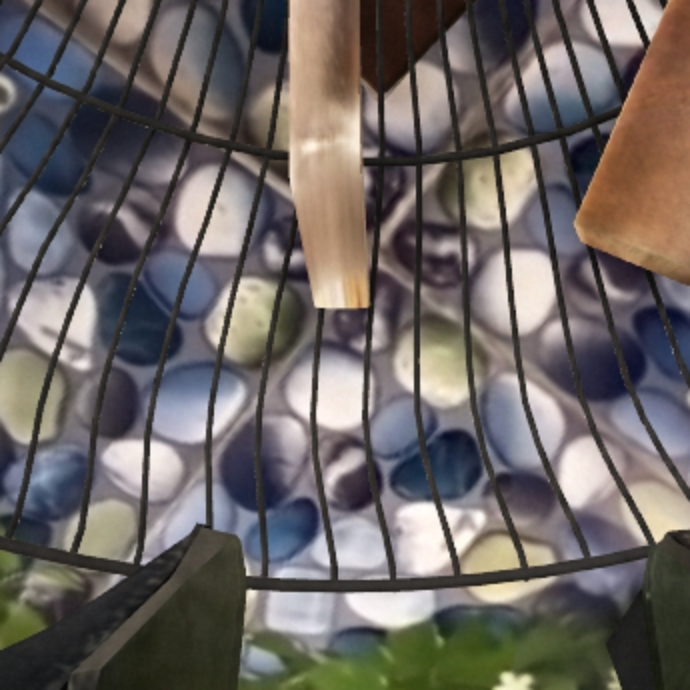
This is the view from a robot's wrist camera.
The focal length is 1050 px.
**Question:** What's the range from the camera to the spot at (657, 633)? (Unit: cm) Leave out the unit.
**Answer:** 12.0

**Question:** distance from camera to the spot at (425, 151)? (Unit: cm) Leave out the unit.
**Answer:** 49.6

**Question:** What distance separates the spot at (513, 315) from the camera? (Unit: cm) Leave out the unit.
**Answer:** 23.5

